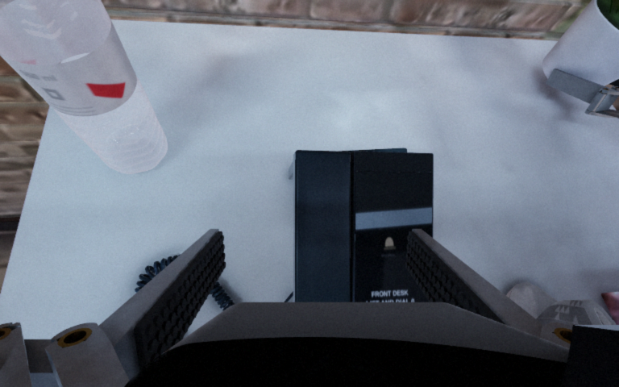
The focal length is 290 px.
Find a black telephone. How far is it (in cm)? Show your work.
Location: (326, 220)
Endpoints: (293, 226), (350, 226)
Size in pixels = 350 - 293 = 57 px
Actual size ≈ 4.6 cm
Distance from the camera = focal length × actual size / size in pixels = 290 × 4.6 / 57 = 23.4 cm
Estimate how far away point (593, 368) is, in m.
0.012
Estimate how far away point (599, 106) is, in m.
0.356
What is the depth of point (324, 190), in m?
0.233
